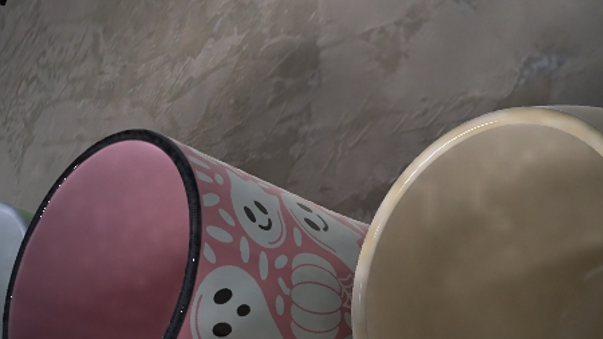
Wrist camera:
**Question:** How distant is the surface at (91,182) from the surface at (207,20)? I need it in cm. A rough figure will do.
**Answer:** About 21 cm.

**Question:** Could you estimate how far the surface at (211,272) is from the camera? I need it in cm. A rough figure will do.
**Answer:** Maybe 27 cm.

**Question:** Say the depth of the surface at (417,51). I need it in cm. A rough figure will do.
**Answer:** 41 cm from the camera.

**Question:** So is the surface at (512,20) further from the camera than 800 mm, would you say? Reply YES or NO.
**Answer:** NO

